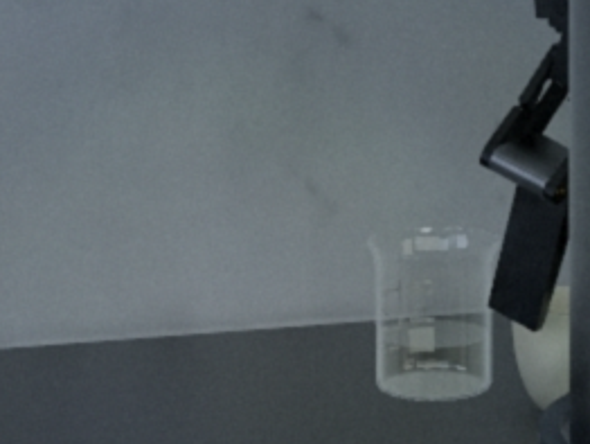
**Question:** What's the z-distance of the clear glass beaker located at (415, 287) from the camera? Reply in plain English.
**Answer:** Depth: 2.16 m.

**Question:** What's the z-distance of the spot at (465, 404) from the camera? Reply in plain English.
**Answer:** Depth: 2.17 m.

**Question:** What's the z-distance of the spot at (478, 170) from the camera? Reply in plain English.
**Answer:** Depth: 2.31 m.

**Question:** What's the z-distance of the spot at (50, 325) from the camera? Reply in plain English.
**Answer:** Depth: 2.28 m.

**Question:** What's the z-distance of the spot at (469, 431) from the camera? Reply in plain English.
**Answer:** Depth: 2.13 m.

**Question:** What's the z-distance of the spot at (266, 190) from the camera? Reply in plain English.
**Answer:** Depth: 2.29 m.

**Question:** Camera distance of the spot at (228, 354)? Reply in plain English.
**Answer:** It's 2.24 m away.

**Question:** What is the distance between the camera and the spot at (320, 98)? Reply in plain English.
**Answer:** 2.29 m, roughly.

